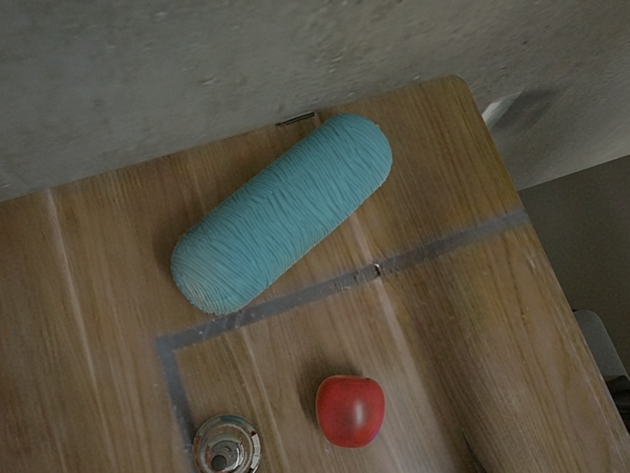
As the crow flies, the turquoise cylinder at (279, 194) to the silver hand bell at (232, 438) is 25.7 cm.
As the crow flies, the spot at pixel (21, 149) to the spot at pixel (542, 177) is 142.9 cm.
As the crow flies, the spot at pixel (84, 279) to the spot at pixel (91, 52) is 28.3 cm.
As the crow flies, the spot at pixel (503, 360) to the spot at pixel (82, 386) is 48.8 cm.
